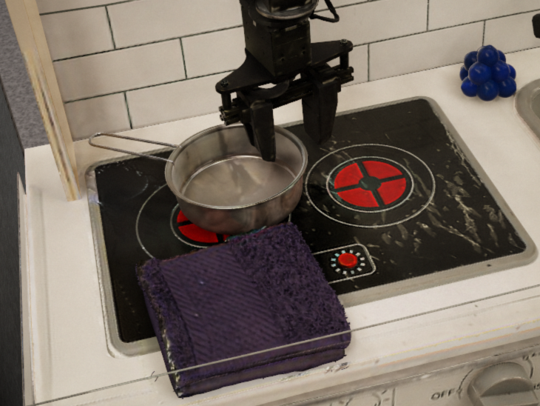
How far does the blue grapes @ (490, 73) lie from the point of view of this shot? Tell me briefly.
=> I'd say 716 millimetres.
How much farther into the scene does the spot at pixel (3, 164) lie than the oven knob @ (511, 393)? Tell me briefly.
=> About 611 millimetres.
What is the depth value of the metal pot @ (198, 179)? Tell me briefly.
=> Estimated at 669 millimetres.
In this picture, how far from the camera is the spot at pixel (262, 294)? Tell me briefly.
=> 559 millimetres.
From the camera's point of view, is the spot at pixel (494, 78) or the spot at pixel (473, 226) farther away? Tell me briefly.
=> The spot at pixel (494, 78), it's more distant.
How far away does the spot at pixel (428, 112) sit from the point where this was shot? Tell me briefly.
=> Approximately 713 millimetres.
